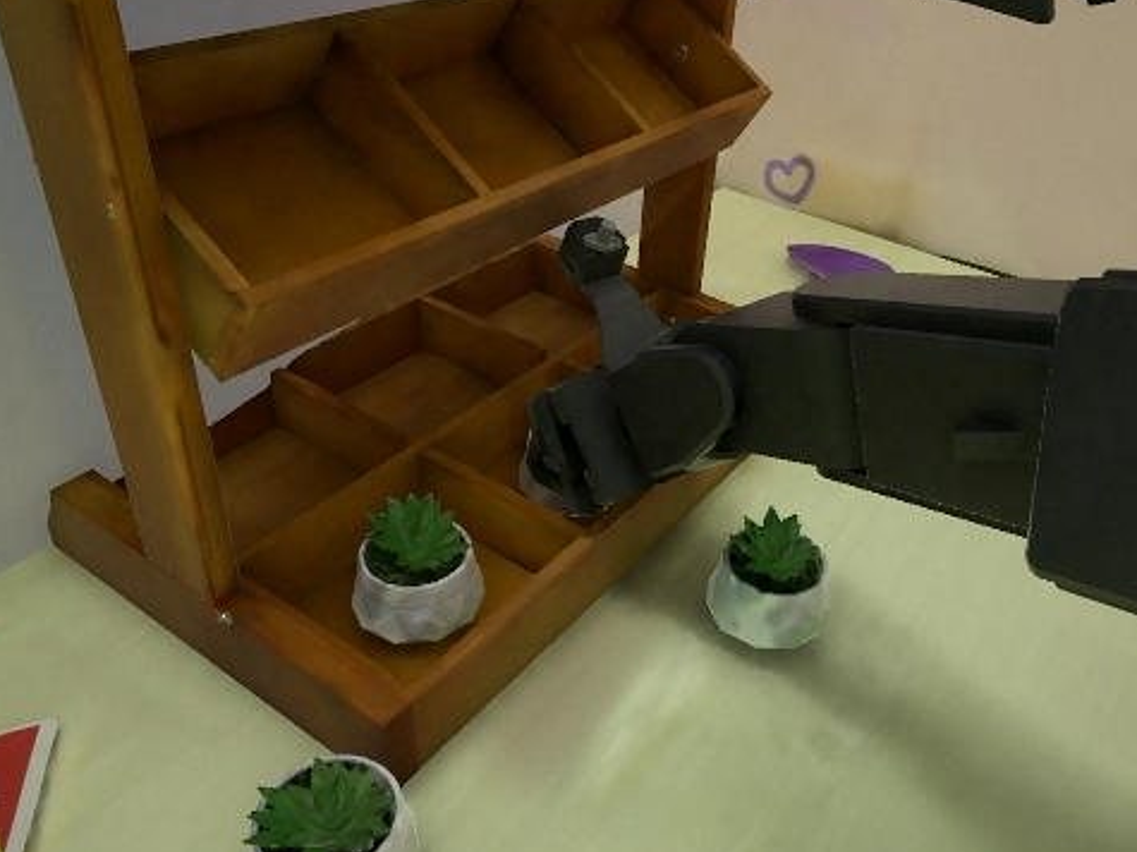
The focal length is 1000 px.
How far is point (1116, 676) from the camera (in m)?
0.535
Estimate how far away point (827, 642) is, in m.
0.537
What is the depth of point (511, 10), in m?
0.556
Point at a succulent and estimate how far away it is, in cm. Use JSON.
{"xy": [429, 592], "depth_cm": 48.5}
